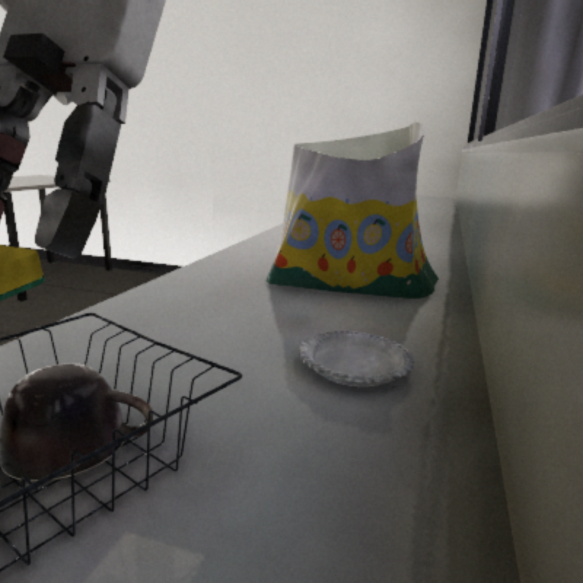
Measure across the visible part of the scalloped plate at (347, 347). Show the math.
Real span ≈ 15.0 cm
Edge pixels: (300, 358), (413, 358)
Span in pixels = 413 − 300 = 113 px
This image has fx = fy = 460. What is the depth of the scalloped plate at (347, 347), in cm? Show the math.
Depth = focal length × real span ÷ span in pixels = 460 × 15.0 ÷ 113 = 61.1 cm
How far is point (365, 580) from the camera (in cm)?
31.7
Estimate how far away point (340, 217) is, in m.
0.849
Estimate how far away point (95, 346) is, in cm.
66.2
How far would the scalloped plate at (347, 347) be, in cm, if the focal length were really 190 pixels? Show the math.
Depth = focal length × real span ÷ span in pixels = 190 × 15.0 ÷ 113 = 25.2 cm
